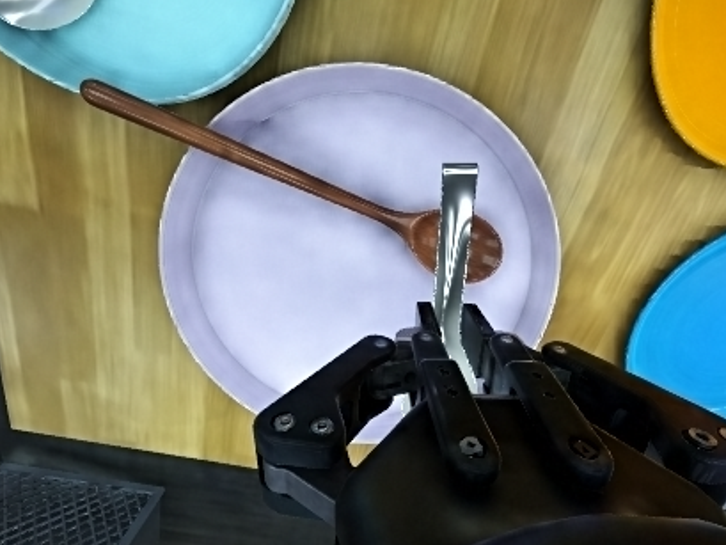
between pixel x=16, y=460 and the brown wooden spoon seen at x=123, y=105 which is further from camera pixel x=16, y=460
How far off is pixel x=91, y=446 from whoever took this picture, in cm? about 125.1 centimeters
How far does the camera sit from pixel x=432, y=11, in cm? about 16.9 centimeters
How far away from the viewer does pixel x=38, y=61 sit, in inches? about 6.9 inches
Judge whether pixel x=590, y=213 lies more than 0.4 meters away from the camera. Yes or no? no
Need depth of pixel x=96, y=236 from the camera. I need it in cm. about 22.0 centimeters
